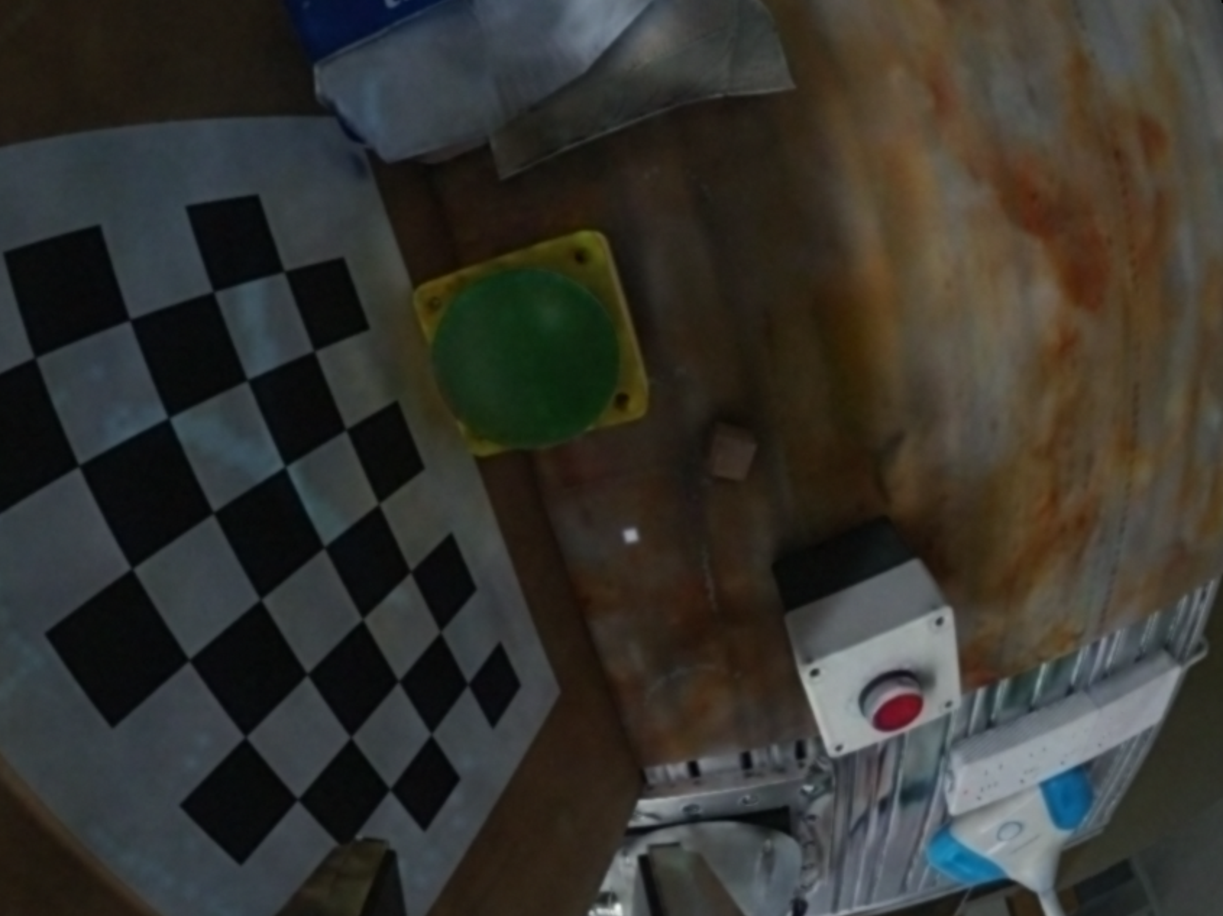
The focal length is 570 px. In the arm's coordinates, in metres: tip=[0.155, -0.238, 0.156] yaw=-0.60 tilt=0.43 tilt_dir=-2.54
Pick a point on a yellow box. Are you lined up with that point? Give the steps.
Yellow box: pixel (556, 349)
Where the gripper would land: (613, 411)
Error right in the picture ≈ -0.014 m
Error up in the picture ≈ 0.049 m
Picture right, in the arm's axes = (cos(yaw), sin(yaw)) = (cos(-0.60), sin(-0.60)) = (0.825, -0.565)
Picture up, in the arm's axes = (-sin(yaw), cos(yaw)) = (0.565, 0.825)
Move = error right × picture right + error up × picture up = -0.014 × (0.825, -0.565) + 0.049 × (0.565, 0.825) = (0.016, 0.048) m
Target = tip + move = (0.155, -0.238) + (0.016, 0.048) = (0.171, -0.190) m
Distance to move = √(0.016² + 0.048²) = 0.051 m
Lined up (within 0.02 m)? 0.051 ≥ 0.02, so no
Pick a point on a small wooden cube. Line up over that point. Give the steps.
Small wooden cube: pixel (718, 450)
Where the gripper would land: (613, 411)
Error right in the picture ≈ 0.049 m
Error up in the picture ≈ -0.009 m
Picture right, in the arm's axes = (cos(yaw), sin(yaw)) = (cos(-0.60), sin(-0.60)) = (0.825, -0.565)
Picture up, in the arm's axes = (-sin(yaw), cos(yaw)) = (0.565, 0.825)
Move = error right × picture right + error up × picture up = 0.049 × (0.825, -0.565) + (-0.009) × (0.565, 0.825) = (0.035, -0.035) m
Target = tip + move = (0.155, -0.238) + (0.035, -0.035) = (0.190, -0.273) m
Distance to move = √(0.035² + (-0.035)²) = 0.049 m
Lined up before moving (within 0.02 m)? 0.049 ≥ 0.02, so no
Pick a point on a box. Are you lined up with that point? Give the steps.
Box: pixel (845, 656)
Where the gripper would land: (613, 411)
Error right in the picture ≈ 0.109 m
Error up in the picture ≈ -0.071 m
Picture right, in the arm's axes = (cos(yaw), sin(yaw)) = (cos(-0.60), sin(-0.60)) = (0.825, -0.565)
Picture up, in the arm's axes = (-sin(yaw), cos(yaw)) = (0.565, 0.825)
Move = error right × picture right + error up × picture up = 0.109 × (0.825, -0.565) + (-0.071) × (0.565, 0.825) = (0.050, -0.120) m
Target = tip + move = (0.155, -0.238) + (0.050, -0.120) = (0.205, -0.358) m
Distance to move = √(0.050² + (-0.120)²) = 0.130 m
Lined up (within 0.02 m)? 0.130 ≥ 0.02, so no
